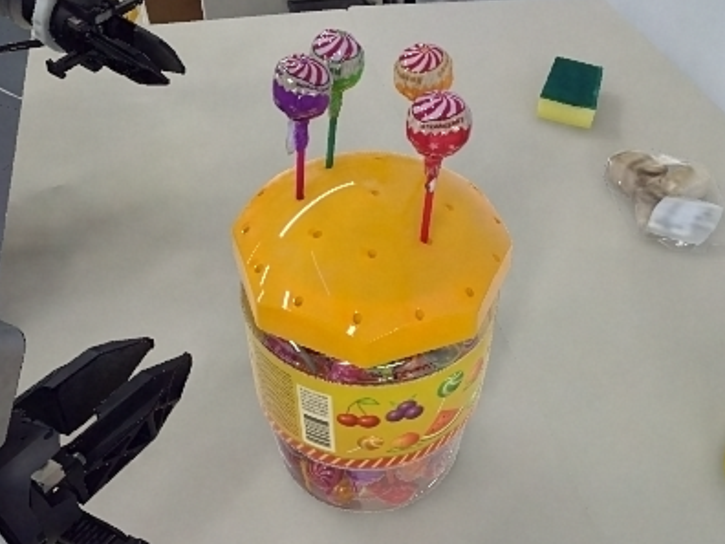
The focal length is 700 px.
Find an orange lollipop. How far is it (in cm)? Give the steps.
Position in the image: (431, 63)
Endpoints: (393, 79), (451, 60)
Size in pixels = √((451 − 393)² + (79 − 60)²) = 61 px
Physical size ≈ 2.8 cm
Distance from the camera = focal length × physical size ÷ size in pixels = 700 × 2.8 ÷ 61 = 32.1 cm
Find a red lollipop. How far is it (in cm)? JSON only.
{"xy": [432, 114], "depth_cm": 28.5}
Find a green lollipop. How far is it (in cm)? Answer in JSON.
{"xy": [332, 41], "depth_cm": 31.9}
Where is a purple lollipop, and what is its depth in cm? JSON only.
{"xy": [308, 94], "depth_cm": 29.9}
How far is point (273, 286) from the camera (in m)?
0.337
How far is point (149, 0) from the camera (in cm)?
166.4
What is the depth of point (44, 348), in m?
0.556
